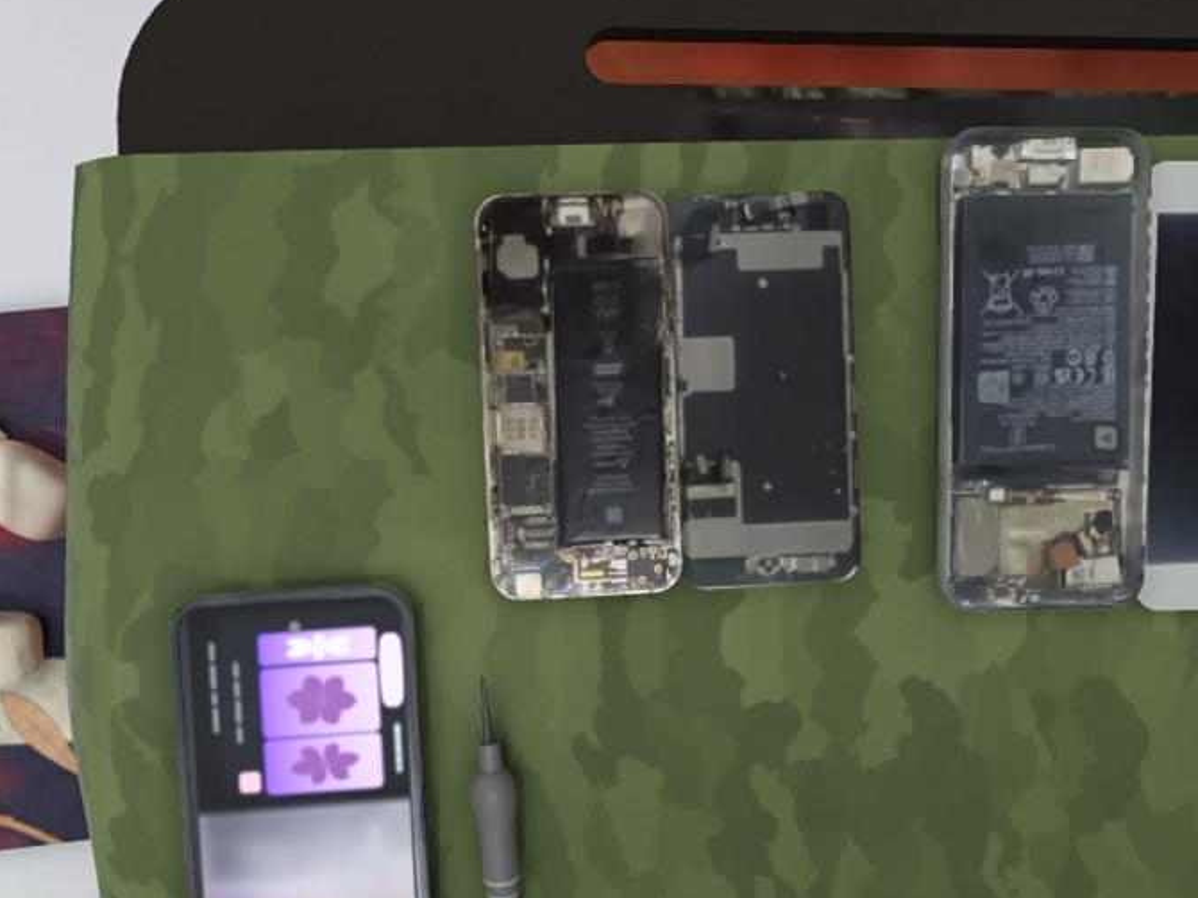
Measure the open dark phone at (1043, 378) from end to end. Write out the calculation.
Real span ≈ 16.9 cm
Edge pixels: (1042, 609), (1046, 127)
Apparent span = √((1046 - 1042)² + (609 - 127)²) = 482 px
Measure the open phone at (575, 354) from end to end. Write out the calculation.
Real span ≈ 13.8 cm
Edge pixels: (569, 191), (586, 595)
Apparent span = √((586 - 569)² + (595 - 191)²) = 404 px
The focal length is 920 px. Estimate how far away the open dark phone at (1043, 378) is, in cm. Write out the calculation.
Distance = focal length · real span / apparent span = 920 · 16.9 / 482 = 32.3 cm
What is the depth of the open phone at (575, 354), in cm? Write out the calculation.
Distance = focal length · real span / apparent span = 920 · 13.8 / 404 = 31.4 cm
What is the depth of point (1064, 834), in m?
0.337
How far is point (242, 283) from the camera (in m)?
0.313
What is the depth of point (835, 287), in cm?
31.9
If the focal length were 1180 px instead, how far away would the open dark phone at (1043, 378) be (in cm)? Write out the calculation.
Distance = focal length · real span / apparent span = 1180 · 16.9 / 482 = 41.4 cm
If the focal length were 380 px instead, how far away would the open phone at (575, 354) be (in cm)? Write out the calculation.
Distance = focal length · real span / apparent span = 380 · 13.8 / 404 = 13.0 cm
